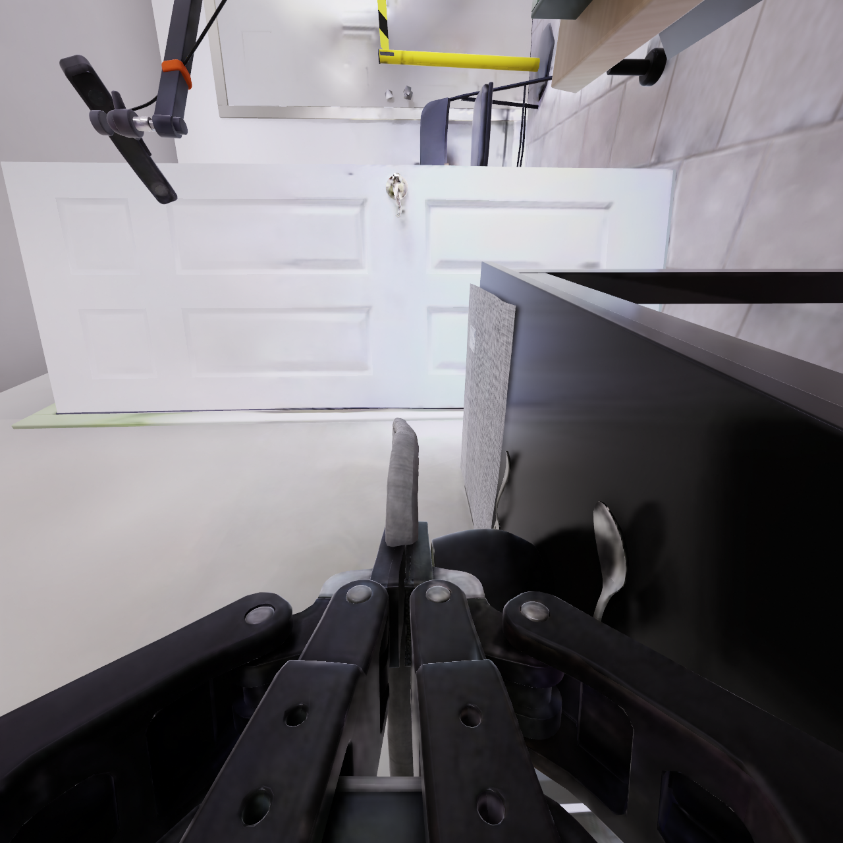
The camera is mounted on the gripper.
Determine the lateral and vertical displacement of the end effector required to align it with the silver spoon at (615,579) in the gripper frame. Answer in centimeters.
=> 12.6 cm to the right; 6.8 cm down
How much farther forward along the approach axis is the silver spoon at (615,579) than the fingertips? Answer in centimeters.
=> 9.2 cm
